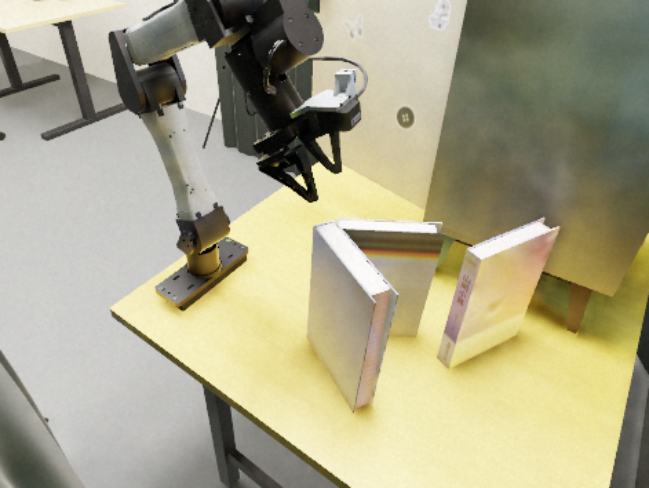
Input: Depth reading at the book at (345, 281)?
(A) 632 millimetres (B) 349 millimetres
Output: (A)
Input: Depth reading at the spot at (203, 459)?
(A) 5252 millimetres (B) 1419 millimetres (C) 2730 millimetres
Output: (B)
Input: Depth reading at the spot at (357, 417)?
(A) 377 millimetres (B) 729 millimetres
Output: (B)
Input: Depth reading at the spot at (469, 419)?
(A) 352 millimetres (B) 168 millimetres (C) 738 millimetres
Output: (C)
